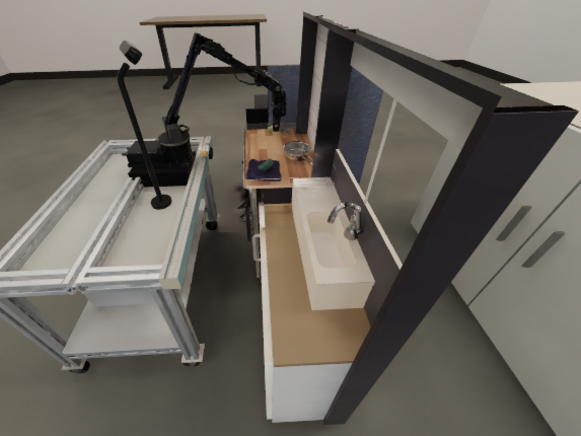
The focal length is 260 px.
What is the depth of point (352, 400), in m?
0.598
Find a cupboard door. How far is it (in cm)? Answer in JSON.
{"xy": [270, 380], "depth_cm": 54.1}
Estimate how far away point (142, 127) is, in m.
2.395
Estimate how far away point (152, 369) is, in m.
0.863
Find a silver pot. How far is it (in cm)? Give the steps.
Location: (304, 149)
Edges: (283, 149), (310, 153)
Size in the image = sqrt((310 - 283)^2 + (153 - 149)^2) = 27 px
Real size ≈ 9.5 cm
Distance = focal length * real size / size in the image = 260 * 9.5 / 27 = 91.5 cm
